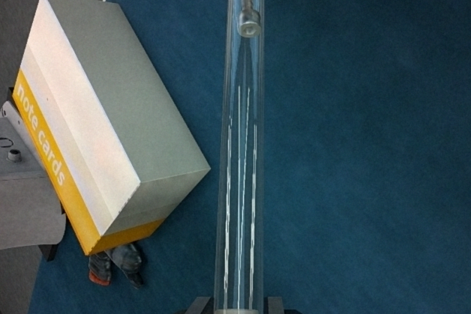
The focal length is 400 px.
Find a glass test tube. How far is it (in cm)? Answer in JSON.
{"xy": [241, 83], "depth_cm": 17.0}
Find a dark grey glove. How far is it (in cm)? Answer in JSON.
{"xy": [99, 266], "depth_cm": 48.2}
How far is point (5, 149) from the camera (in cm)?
53.6
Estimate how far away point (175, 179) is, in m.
0.322
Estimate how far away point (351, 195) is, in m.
0.262
